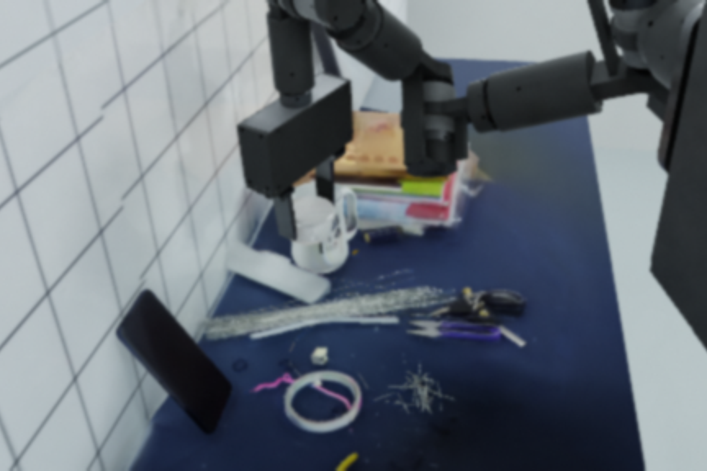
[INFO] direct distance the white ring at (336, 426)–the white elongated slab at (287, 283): 11.3 in
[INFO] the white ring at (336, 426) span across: 3.5 in
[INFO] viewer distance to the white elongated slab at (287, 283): 43.5 in
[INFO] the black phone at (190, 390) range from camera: 34.0 in
